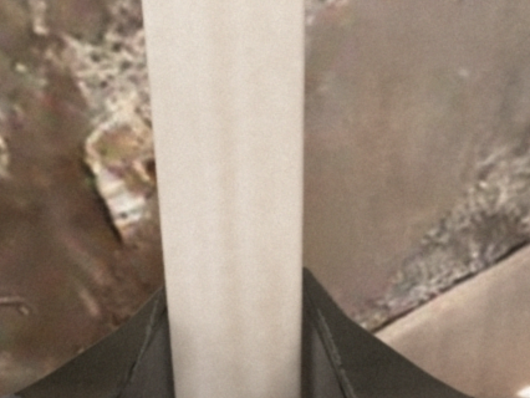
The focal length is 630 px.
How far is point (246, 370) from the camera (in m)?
0.118
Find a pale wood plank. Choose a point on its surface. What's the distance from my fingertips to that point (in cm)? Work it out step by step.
Where the fingertips would meet: at (240, 263), depth ≈ 14.4 cm
Pale wood plank: at (229, 143), depth ≈ 10.0 cm
Ahead = object depth - fingertip depth = 10.0 - 14.4 = -4.4 cm
Right of the fingertips ≈ 0.0 cm
Down from the fingertips ≈ -1.9 cm
Total distance = √(ahead² + right² + down²) = √((-4.4)² + 0.0² + (-1.9)²) = 4.8 cm
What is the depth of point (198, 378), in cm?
11.8
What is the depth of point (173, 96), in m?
0.097
